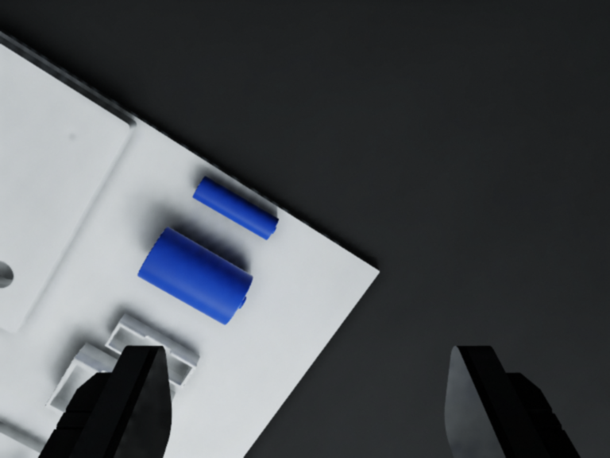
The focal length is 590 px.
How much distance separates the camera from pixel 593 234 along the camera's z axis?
356 mm

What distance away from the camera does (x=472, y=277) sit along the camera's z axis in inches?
14.34

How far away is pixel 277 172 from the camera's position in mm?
347

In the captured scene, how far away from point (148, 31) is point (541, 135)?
23.0cm

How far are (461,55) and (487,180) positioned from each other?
7.4cm

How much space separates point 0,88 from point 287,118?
156mm

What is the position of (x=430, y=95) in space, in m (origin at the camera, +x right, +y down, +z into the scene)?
(0.072, -0.076, 0.333)

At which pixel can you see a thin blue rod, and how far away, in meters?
(257, 219), 0.334 meters

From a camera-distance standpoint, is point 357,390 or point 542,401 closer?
point 542,401

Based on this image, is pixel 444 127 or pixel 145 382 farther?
pixel 444 127

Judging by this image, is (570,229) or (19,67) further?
(570,229)

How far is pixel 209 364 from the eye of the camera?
37.6 cm

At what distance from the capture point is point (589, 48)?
32.5cm

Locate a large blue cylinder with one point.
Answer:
(219, 294)

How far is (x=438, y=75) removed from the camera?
1.083 ft

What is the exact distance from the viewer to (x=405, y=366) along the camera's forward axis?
382 mm

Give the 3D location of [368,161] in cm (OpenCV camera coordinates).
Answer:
(3.7, -4.0, 34.4)

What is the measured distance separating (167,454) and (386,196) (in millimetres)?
227

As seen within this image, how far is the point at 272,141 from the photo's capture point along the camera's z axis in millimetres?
342
